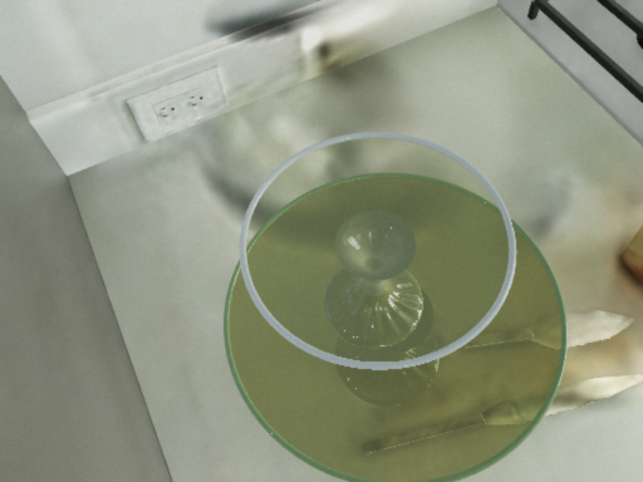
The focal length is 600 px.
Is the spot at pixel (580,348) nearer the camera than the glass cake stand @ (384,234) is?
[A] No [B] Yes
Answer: [A]
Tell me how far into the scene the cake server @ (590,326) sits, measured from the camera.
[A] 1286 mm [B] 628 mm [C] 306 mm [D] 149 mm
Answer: [B]
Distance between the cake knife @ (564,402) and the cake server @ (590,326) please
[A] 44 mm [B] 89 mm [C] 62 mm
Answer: [B]
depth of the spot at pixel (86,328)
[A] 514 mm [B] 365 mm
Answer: [A]
